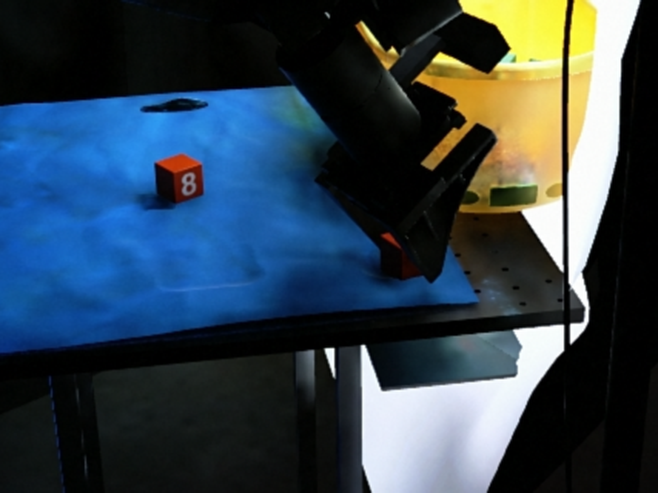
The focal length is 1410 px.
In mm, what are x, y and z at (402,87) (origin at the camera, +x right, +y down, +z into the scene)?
(52, -111, 983)

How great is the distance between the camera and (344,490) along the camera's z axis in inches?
47.36

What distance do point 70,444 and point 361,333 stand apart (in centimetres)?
28.4

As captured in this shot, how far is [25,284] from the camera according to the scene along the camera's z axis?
42.21 inches

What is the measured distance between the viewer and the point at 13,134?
1337 millimetres

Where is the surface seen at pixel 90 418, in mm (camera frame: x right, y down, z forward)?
(-247, 178, 1458)

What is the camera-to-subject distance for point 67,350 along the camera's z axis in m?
0.986

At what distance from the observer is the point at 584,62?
3.578 ft

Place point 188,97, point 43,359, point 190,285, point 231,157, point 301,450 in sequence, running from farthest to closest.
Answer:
1. point 301,450
2. point 188,97
3. point 231,157
4. point 190,285
5. point 43,359

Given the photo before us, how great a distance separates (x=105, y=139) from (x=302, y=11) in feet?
1.558

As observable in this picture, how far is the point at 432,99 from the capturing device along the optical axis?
100.3cm

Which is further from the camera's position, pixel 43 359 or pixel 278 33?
pixel 43 359

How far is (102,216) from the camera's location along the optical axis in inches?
46.12

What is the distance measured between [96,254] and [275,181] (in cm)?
19.4

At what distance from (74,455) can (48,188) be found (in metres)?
0.238

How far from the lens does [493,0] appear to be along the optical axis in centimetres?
134.2

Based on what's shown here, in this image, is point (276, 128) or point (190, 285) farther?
point (276, 128)
